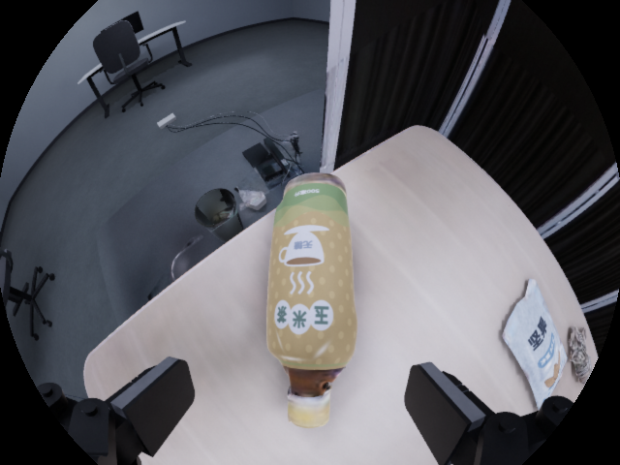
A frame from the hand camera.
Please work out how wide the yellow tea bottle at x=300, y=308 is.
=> 64 millimetres
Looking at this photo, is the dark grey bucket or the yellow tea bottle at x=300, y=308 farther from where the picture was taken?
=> the dark grey bucket
